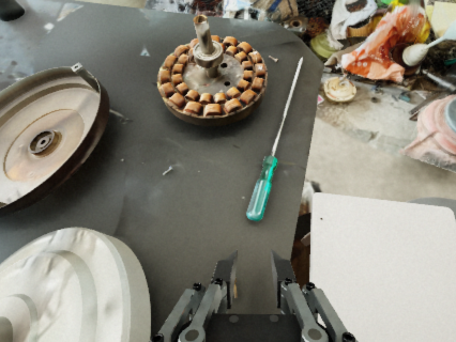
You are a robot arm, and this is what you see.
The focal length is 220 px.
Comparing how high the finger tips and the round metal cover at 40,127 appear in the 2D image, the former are lower.
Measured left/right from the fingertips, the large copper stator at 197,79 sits 7.5 cm left.
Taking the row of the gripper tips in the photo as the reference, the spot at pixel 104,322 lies below it.
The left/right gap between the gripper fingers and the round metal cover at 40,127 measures 29.2 cm left.
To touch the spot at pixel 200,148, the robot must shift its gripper 7.2 cm left, 9.8 cm up and 9.8 cm forward.
